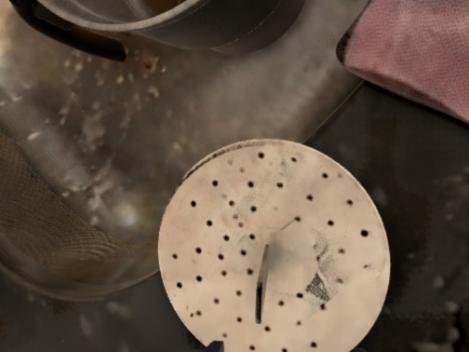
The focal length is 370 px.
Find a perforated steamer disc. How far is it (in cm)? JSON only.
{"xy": [292, 256], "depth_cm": 18.3}
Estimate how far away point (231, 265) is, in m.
0.191
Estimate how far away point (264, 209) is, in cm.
18.4
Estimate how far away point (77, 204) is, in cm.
31.0
